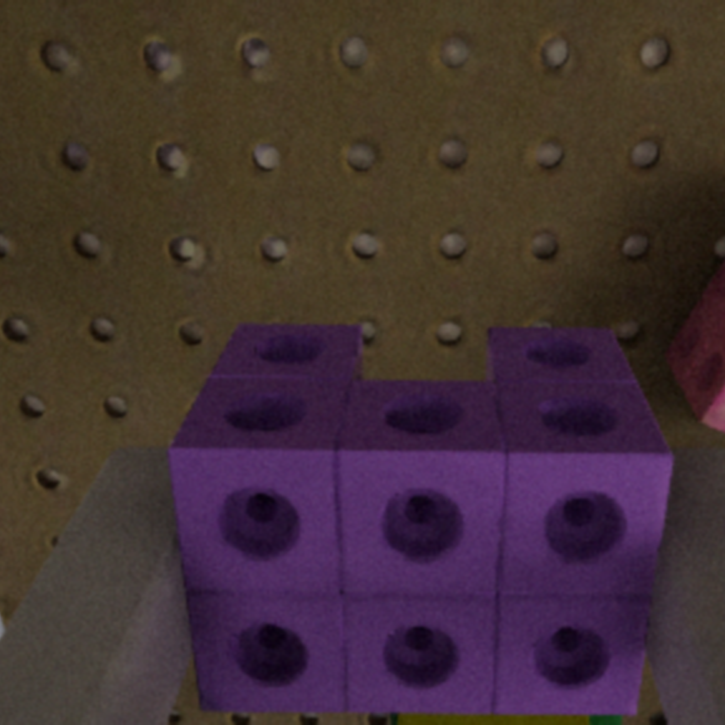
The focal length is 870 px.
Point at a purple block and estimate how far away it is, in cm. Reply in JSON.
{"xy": [361, 517], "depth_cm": 10.5}
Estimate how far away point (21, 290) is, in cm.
24.8
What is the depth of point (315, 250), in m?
0.24
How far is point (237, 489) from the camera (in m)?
0.10
